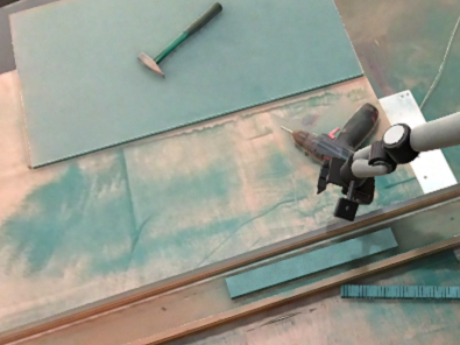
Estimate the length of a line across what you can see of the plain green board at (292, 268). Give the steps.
Real size ≈ 39.9 cm
Opposite edges: (228, 289), (394, 237)
Apparent size = sqrt((394 - 228)^2 + (289 - 237)^2) = 174 px
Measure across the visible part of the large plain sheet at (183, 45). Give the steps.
Real size ≈ 89.0 cm
Opposite edges: (20, 92), (335, 3)
Apparent size = sqrt((335 - 20)^2 + (92 - 3)^2) = 327 px
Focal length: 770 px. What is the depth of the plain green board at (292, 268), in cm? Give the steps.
Distance = focal length * real size / apparent size = 770 * 39.9 / 174 = 176.6 cm
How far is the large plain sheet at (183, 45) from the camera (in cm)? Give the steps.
Distance = focal length * real size / apparent size = 770 * 89.0 / 327 = 209.6 cm
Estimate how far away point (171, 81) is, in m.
2.051
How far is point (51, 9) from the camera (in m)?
2.213
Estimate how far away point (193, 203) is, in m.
1.901
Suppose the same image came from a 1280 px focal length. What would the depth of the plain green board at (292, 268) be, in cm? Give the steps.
Distance = focal length * real size / apparent size = 1280 * 39.9 / 174 = 293.5 cm
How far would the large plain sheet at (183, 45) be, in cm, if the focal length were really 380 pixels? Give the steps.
Distance = focal length * real size / apparent size = 380 * 89.0 / 327 = 103.4 cm
